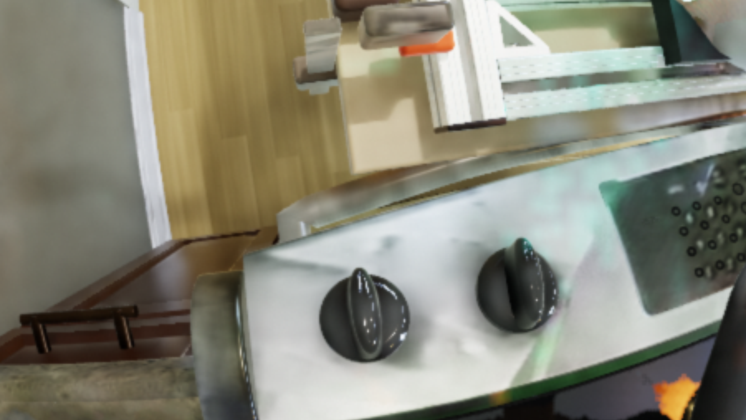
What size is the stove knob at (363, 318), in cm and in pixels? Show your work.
Physical span ≈ 4.6 cm
Edges: (332, 350), (396, 286)
Span in pixels = sqrt((396 - 332)^2 + (350 - 286)^2) = 91 px
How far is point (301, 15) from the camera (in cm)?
113.4
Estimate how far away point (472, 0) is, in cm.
29.5
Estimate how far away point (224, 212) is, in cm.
113.4
